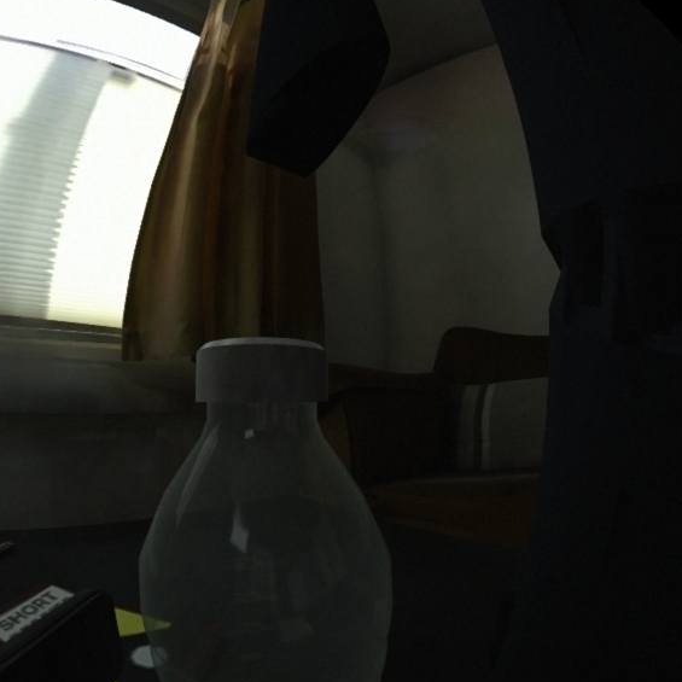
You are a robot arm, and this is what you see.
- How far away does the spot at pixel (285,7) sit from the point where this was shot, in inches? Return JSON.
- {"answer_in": 5.2}
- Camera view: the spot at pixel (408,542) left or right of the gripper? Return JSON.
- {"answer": "right"}
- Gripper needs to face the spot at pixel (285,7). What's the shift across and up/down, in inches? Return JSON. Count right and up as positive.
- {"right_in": -0.5, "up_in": 11.7}
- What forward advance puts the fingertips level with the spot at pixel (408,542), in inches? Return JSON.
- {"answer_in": 13.8}
